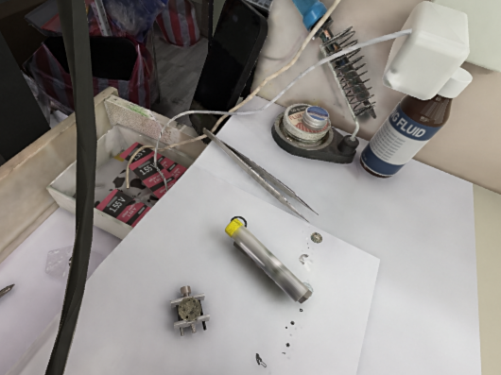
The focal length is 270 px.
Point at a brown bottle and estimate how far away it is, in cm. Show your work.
Location: (379, 160)
Opposite edges: (389, 115), (421, 147)
Size in pixels = √((421 - 389)² + (147 - 115)²) = 45 px
Actual size ≈ 4.5 cm
Depth = focal length · actual size / size in pixels = 270 · 4.5 / 45 = 27.0 cm
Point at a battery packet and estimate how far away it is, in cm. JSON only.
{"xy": [142, 170], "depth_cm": 42.4}
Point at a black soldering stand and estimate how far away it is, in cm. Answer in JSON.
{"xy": [334, 141], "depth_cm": 31.9}
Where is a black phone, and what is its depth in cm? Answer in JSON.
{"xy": [236, 21], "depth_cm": 31.7}
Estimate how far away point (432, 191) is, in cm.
31.0
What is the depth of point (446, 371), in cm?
20.7
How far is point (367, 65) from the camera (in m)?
0.286
